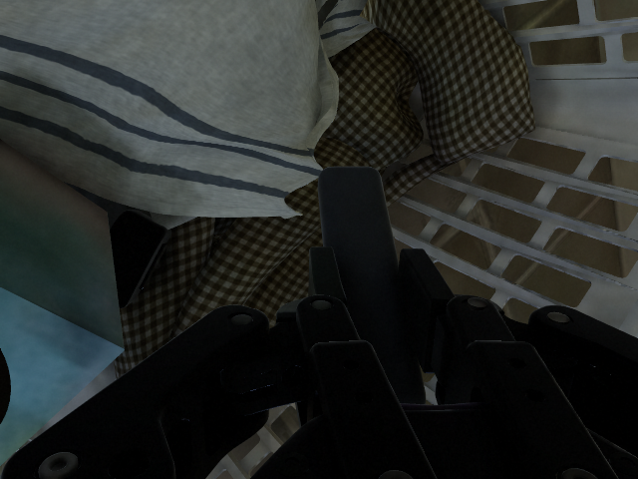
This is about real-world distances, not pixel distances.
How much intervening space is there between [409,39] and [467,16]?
48 mm

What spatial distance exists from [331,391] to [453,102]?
1.263ft

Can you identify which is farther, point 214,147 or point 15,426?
point 214,147

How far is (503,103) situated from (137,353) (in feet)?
1.079

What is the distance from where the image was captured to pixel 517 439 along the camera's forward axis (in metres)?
0.079

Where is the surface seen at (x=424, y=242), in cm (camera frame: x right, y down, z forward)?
(8.7, 0.3, 44.8)

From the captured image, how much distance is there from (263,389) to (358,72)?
361 mm

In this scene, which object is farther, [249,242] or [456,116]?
[456,116]

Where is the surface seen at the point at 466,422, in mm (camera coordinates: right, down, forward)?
(25, 31, 91)

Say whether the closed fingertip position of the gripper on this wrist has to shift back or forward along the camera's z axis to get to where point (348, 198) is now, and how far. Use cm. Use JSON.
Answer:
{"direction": "forward", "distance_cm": 1.9}

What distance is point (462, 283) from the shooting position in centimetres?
64.8

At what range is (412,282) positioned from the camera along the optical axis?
153 millimetres

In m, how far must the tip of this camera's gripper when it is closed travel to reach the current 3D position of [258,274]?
0.216

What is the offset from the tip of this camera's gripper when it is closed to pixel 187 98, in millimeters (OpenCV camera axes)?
(-83, -85, 109)

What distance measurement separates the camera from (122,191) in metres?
0.323

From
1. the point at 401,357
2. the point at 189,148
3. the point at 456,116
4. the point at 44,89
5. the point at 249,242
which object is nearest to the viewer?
the point at 401,357

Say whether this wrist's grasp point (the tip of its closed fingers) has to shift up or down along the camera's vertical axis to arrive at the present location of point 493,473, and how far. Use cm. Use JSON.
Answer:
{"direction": "down", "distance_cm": 2.3}

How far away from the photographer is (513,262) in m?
0.701

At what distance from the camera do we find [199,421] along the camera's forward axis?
0.335 ft

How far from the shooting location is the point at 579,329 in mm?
117

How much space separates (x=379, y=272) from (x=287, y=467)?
3.78 inches

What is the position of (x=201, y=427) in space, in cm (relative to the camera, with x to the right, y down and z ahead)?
(-2.2, 3.6, 10.3)

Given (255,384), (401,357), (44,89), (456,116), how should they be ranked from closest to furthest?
(255,384)
(401,357)
(44,89)
(456,116)

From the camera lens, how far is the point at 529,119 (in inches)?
16.88

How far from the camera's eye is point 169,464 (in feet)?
0.252

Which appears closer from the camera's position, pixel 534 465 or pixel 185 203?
pixel 534 465

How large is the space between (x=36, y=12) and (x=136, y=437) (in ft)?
0.755
